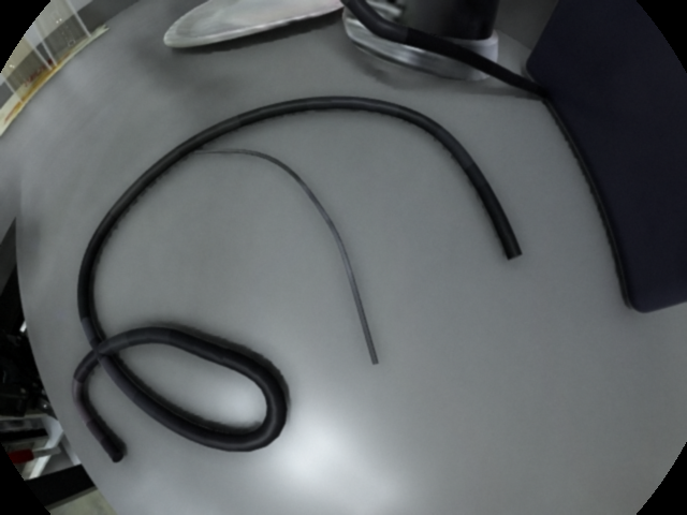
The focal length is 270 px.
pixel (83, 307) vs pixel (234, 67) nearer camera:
Pixel (83, 307)
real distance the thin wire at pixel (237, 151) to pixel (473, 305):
6.1 inches
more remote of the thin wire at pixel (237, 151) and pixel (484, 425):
The thin wire at pixel (237, 151)
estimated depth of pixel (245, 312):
4.6 inches
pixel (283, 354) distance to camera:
4.4 inches
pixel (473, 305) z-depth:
4.7 inches
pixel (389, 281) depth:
4.9 inches
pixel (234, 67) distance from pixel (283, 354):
9.1 inches
